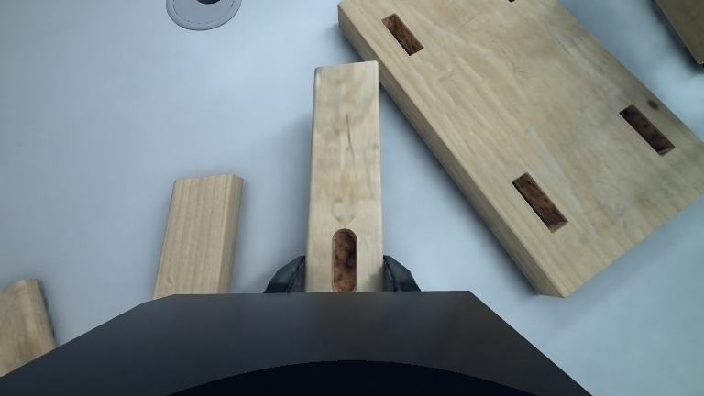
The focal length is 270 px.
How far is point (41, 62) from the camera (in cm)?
20.2
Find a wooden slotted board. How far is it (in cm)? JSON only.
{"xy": [501, 86], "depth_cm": 17.4}
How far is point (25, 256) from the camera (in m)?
0.165
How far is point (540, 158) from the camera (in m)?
0.161
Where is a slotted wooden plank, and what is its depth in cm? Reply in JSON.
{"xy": [352, 206], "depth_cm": 12.3}
